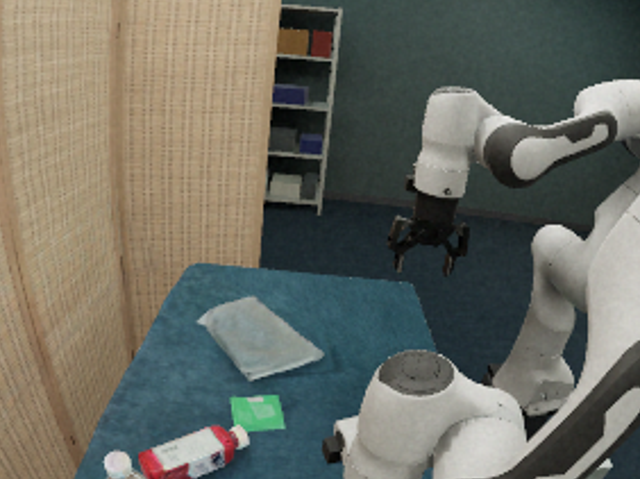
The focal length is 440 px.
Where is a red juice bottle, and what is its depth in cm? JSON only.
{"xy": [209, 450], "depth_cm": 67.0}
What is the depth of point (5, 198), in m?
0.85
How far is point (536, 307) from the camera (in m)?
0.82
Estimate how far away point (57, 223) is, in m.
1.07
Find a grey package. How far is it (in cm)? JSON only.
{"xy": [282, 346], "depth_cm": 99.9}
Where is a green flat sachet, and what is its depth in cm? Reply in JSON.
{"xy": [250, 407], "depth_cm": 83.7}
